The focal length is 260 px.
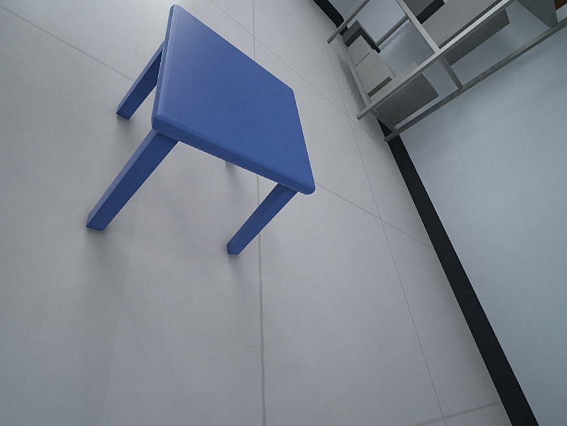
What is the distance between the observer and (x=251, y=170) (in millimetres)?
377

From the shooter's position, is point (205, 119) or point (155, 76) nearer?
point (205, 119)

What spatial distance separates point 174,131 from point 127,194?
156mm

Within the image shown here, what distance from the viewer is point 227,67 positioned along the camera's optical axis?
42.7 cm

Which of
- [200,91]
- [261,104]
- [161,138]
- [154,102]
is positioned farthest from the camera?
[261,104]

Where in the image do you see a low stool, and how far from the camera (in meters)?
(236, 118), 0.379 meters

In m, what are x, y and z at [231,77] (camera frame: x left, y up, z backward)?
(0.086, 0.224, -0.421)

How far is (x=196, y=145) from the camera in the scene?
0.32 metres

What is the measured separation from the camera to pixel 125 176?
351 millimetres

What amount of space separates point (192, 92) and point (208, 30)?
0.600 feet

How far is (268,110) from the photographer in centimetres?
45.9

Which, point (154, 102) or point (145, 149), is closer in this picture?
point (154, 102)

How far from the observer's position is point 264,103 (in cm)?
46.0

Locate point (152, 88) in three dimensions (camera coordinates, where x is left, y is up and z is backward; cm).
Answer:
(26.5, 25.3, -50.4)

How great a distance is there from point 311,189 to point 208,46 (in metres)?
0.29

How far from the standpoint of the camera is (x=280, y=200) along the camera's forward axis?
480 mm

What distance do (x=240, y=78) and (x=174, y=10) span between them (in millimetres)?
139

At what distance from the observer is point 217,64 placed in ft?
1.34
